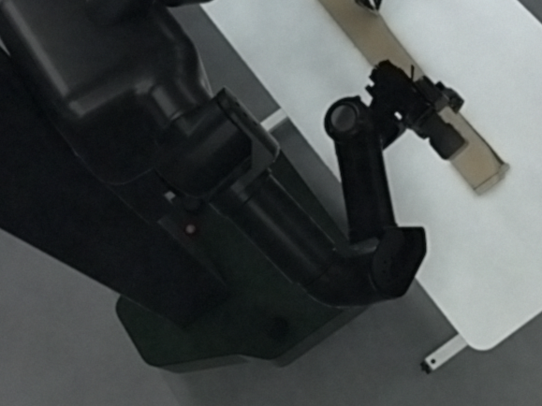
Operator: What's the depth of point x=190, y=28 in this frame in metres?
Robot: 2.60
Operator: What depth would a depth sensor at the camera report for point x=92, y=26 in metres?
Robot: 0.87
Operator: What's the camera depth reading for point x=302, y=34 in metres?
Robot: 1.53
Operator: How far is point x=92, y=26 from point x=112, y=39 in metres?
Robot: 0.04
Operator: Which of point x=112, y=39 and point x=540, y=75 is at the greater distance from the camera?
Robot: point x=540, y=75
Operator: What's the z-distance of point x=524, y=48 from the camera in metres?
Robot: 1.41
